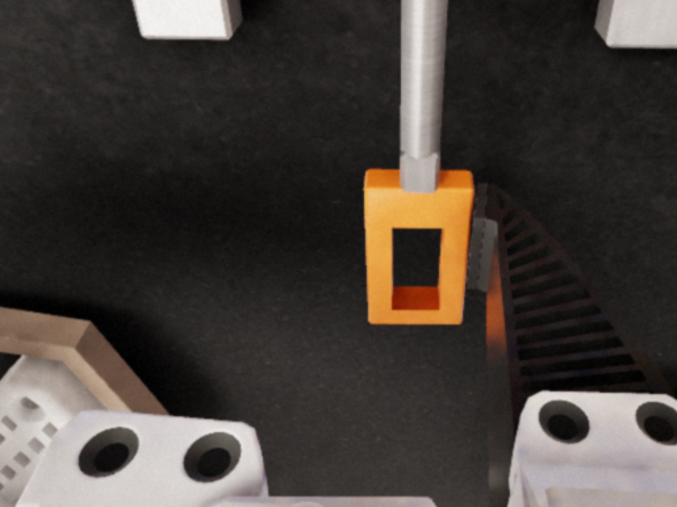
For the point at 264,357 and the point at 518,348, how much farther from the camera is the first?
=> 12.3 cm
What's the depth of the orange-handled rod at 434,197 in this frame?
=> 10.7 cm
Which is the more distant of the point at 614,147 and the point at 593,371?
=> The point at 614,147
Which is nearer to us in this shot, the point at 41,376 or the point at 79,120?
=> The point at 79,120
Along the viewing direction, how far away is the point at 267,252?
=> 17.0 cm
